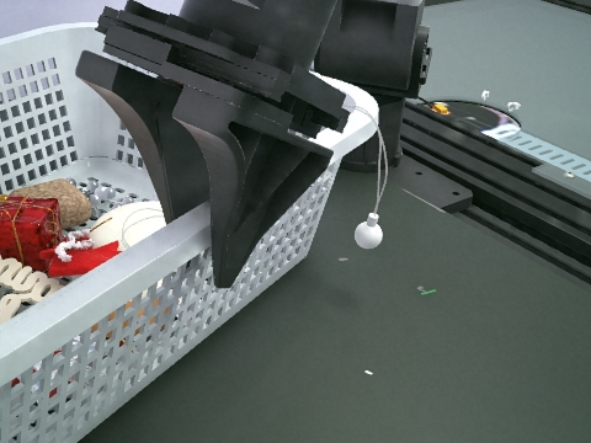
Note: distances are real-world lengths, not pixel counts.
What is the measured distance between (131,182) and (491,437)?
32.3 cm

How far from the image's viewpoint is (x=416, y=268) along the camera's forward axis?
52.2 cm

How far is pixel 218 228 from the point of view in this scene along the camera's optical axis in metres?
0.331

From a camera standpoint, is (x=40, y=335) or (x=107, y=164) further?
(x=107, y=164)

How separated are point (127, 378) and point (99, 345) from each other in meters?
0.048

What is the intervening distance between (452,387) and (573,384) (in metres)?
0.068

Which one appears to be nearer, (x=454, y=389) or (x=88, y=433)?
(x=88, y=433)

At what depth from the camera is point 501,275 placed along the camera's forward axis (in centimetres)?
52.4

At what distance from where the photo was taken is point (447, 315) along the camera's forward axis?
0.479 meters

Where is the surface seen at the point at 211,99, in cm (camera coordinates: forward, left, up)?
(26.6, 2.9, 4.1)

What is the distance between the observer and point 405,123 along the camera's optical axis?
0.742m

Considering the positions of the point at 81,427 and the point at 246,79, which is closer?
the point at 246,79

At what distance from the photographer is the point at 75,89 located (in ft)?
1.919

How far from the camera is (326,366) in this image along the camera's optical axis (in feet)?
1.409

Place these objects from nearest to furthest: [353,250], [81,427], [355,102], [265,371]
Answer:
1. [81,427]
2. [265,371]
3. [355,102]
4. [353,250]

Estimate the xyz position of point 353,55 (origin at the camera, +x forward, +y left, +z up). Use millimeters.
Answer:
(578, -43, 121)

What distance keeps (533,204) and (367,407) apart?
28.0 cm

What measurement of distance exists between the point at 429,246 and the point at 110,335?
236mm

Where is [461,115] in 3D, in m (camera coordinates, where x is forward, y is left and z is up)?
(0.762, -0.158, 0.102)

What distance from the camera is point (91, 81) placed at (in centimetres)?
28.7

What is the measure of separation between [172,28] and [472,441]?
0.247 metres

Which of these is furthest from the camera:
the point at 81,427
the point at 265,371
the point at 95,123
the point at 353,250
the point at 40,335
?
the point at 95,123

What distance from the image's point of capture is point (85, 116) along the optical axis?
0.595 meters
